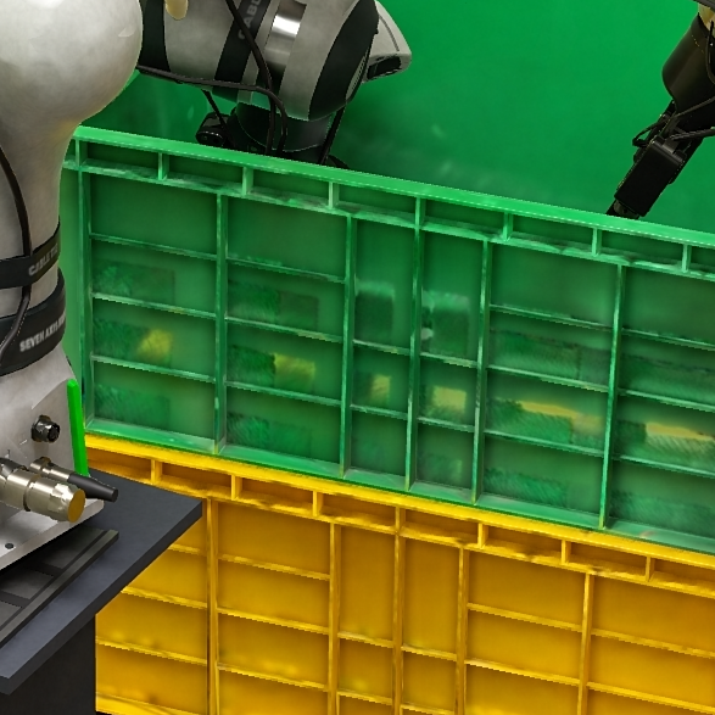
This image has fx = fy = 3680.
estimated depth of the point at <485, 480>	2.70 m.
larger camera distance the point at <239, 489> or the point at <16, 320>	The point at <239, 489>.
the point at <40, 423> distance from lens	2.29 m.
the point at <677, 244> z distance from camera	2.55 m.
